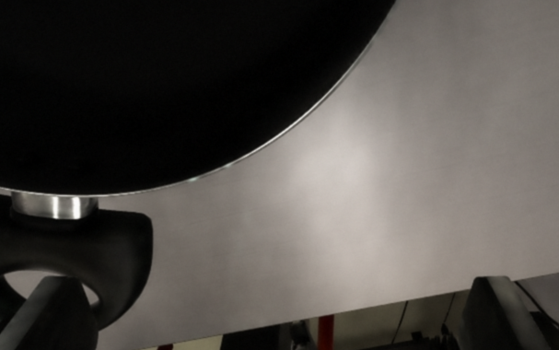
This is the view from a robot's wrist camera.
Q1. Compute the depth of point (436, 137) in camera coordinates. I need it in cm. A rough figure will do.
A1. 25 centimeters.

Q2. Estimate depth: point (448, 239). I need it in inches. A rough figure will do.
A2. 11 inches.

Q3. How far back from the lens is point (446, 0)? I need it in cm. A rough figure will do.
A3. 21 centimeters.

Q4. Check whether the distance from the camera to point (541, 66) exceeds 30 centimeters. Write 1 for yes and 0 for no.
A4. 0

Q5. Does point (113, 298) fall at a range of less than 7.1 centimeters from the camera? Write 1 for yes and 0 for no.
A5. 0

